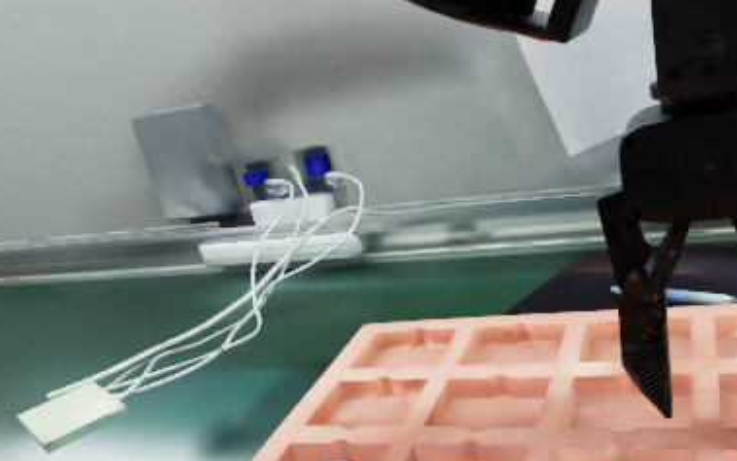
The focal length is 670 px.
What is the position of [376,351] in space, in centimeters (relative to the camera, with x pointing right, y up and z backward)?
(0.9, -11.1, -60.9)

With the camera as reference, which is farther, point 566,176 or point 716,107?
point 566,176

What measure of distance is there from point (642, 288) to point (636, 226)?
33mm

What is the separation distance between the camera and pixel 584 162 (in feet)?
2.67

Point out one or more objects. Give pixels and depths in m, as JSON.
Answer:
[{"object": "pale rectangular block", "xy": [51, 421], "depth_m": 0.673}]

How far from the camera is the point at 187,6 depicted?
100.2 cm

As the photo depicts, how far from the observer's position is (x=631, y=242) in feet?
1.12

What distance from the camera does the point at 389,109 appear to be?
911 millimetres

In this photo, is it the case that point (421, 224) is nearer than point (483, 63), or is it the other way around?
point (483, 63)

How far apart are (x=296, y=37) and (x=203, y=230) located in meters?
0.34

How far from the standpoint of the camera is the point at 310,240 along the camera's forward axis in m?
0.97

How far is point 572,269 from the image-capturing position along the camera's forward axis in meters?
0.76

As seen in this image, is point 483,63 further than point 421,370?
Yes

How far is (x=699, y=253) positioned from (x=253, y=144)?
0.63 meters

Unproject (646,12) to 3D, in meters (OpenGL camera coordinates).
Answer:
(0.256, 0.196, -0.621)

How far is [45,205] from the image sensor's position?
1270 millimetres

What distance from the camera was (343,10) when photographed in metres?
0.90

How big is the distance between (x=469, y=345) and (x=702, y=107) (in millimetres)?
302
